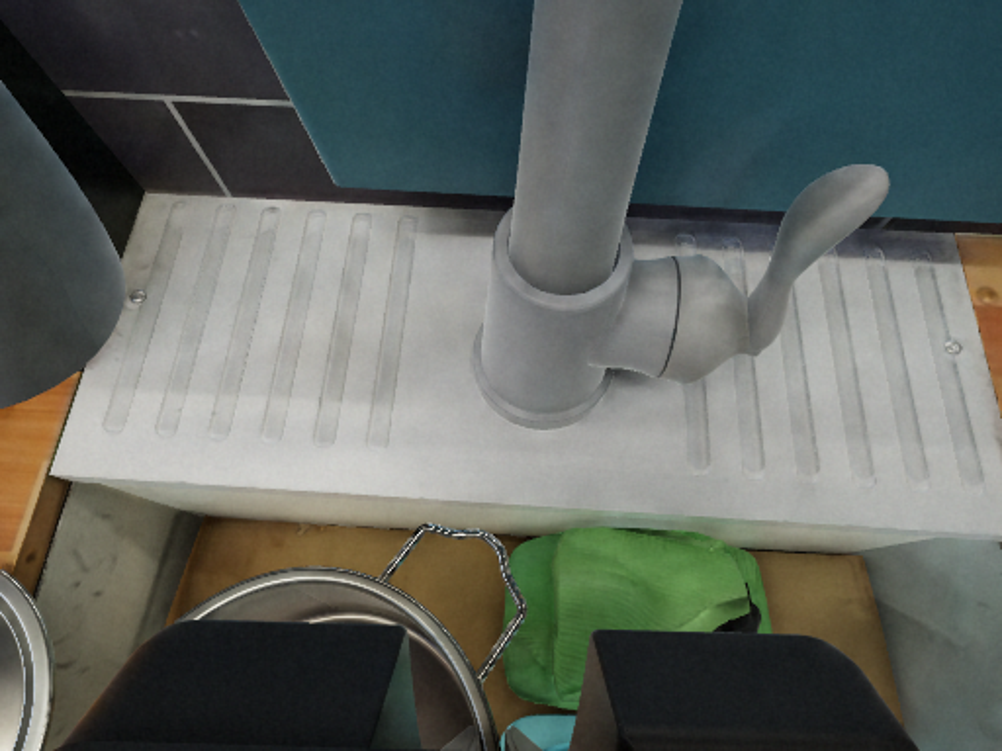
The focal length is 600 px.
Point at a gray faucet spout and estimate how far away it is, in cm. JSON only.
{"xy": [593, 116], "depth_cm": 9.2}
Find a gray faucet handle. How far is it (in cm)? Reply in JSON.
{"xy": [725, 331], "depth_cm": 15.7}
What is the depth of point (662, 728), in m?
0.04
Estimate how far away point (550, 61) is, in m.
0.09
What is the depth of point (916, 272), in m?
0.23
